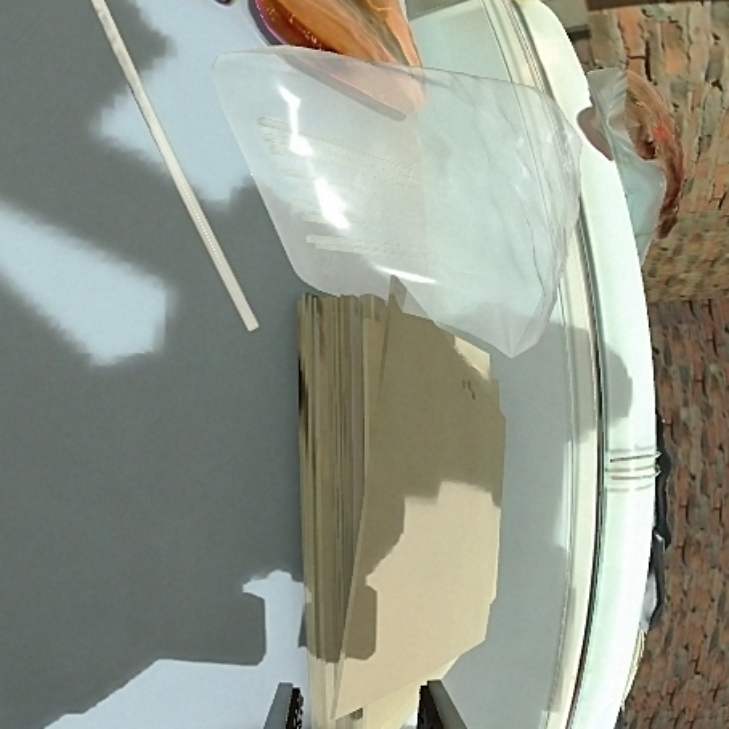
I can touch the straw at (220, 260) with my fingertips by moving 0.04 meters left, 0.14 meters up and 0.01 meters forward.
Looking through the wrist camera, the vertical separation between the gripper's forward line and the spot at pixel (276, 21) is 0.27 meters up.
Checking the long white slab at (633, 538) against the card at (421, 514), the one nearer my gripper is the card.
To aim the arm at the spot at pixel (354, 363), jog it 0.00 meters left and 0.11 meters up.
